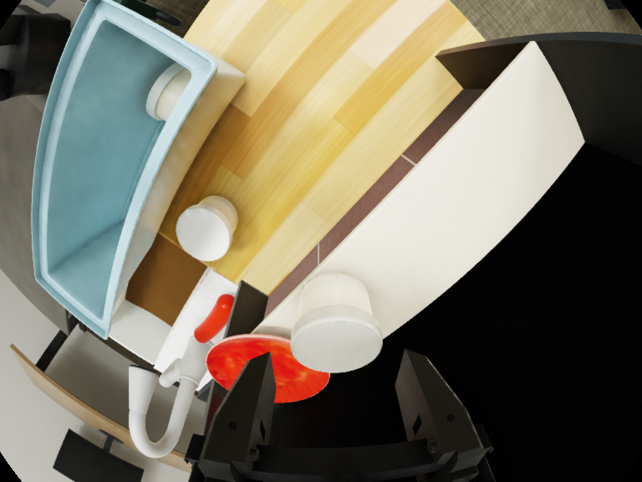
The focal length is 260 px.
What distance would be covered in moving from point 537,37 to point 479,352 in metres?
0.171

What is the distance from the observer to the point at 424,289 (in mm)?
152

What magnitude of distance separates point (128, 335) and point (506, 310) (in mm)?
645

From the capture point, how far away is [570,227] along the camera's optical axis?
0.311ft

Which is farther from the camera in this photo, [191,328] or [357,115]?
[191,328]

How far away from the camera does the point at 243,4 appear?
0.166 m

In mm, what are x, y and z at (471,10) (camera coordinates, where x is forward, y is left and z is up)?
(624, -583, 889)

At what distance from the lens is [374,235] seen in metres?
0.133

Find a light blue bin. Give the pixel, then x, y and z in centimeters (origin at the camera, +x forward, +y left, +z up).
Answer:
(131, 183), at (24.3, 21.6, 6.5)

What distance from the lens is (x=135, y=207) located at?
12.8 centimetres

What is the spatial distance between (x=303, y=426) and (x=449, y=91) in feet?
1.070

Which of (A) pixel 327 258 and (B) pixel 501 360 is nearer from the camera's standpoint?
(B) pixel 501 360

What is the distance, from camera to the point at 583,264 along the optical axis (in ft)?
0.265

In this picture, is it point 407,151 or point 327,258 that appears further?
point 407,151

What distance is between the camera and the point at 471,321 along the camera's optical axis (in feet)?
0.407

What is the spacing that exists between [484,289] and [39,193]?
1.028ft

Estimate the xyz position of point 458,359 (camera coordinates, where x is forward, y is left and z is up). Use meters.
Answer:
(0.117, -0.073, -0.062)

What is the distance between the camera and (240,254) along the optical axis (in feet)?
0.979
